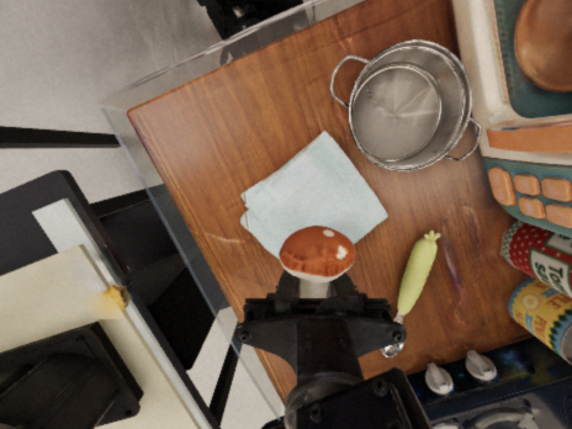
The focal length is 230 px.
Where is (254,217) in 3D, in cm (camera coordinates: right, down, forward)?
(-2.9, 0.1, 24.1)

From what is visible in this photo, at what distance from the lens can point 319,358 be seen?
0.115 meters

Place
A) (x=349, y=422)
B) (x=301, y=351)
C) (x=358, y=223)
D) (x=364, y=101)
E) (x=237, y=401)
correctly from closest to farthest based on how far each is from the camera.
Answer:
(x=349, y=422)
(x=301, y=351)
(x=364, y=101)
(x=358, y=223)
(x=237, y=401)

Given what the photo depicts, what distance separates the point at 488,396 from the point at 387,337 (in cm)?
22.0

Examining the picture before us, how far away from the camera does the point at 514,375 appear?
245mm

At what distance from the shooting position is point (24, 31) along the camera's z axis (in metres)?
0.810

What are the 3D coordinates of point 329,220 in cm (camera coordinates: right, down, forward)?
(4.7, 0.3, 23.3)

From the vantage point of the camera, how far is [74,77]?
844mm

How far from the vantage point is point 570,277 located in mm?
179

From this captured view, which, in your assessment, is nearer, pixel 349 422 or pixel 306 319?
pixel 349 422

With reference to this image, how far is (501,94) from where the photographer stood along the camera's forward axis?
0.170m

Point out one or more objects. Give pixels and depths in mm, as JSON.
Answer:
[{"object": "spoon", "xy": [409, 289], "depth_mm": 243}, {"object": "light blue napkin", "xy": [344, 207], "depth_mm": 229}, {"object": "silver metal pot", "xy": [416, 83], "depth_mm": 198}]

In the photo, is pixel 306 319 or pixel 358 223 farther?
pixel 358 223

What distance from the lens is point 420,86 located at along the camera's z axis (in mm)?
198

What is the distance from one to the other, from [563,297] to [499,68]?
0.227 metres

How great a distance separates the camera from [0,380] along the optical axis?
26.1 cm

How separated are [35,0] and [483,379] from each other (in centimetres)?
148.6

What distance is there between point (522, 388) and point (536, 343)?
61mm
